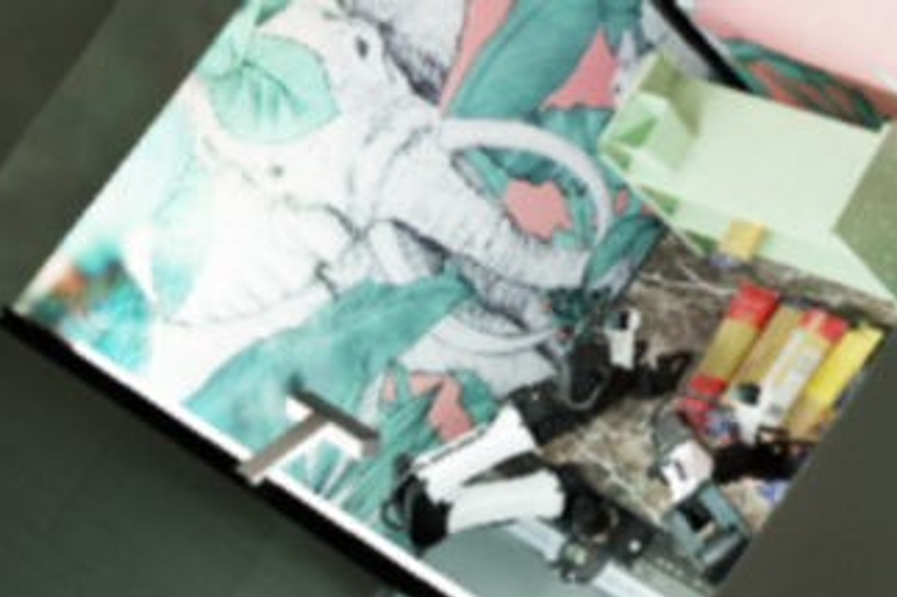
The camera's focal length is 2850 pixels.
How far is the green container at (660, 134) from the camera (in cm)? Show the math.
Actual span ≈ 11.5 cm
Edge pixels: (625, 111), (686, 152)
Span in pixels = √((686 − 625)² + (152 − 111)²) = 73 px
Distance from the camera = focal length × actual span ÷ span in pixels = 2850 × 11.5 ÷ 73 = 449.0 cm
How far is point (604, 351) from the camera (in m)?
4.327
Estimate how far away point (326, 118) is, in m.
4.280
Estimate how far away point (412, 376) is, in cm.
461.5
